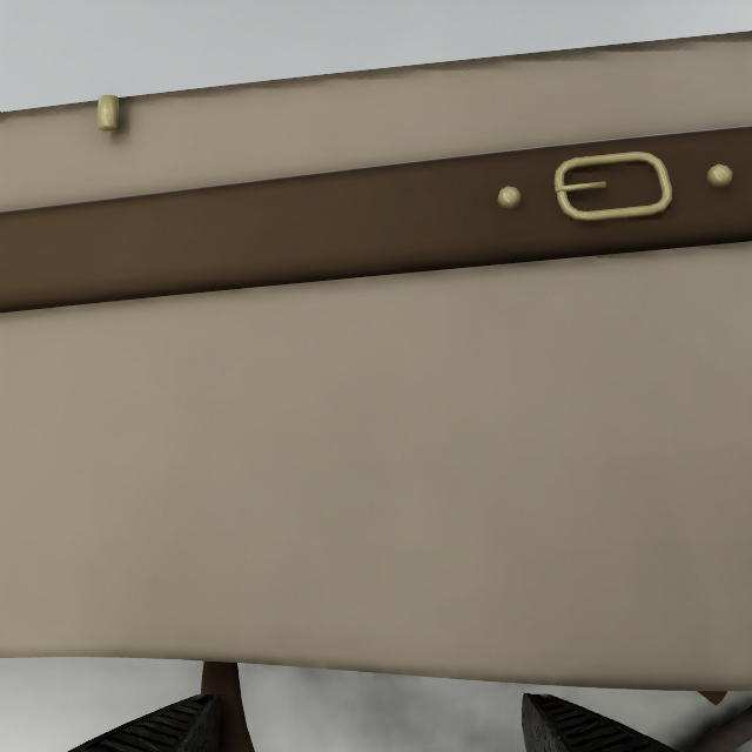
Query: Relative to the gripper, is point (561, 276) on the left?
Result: no
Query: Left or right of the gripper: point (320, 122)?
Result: left
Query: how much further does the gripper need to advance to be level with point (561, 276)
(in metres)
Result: 0.017 metres
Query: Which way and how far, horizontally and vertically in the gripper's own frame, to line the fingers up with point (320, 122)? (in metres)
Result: 0.014 metres to the left; 0.137 metres up
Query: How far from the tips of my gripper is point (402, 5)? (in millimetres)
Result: 180 millimetres
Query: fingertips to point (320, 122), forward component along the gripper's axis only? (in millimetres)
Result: 43 millimetres
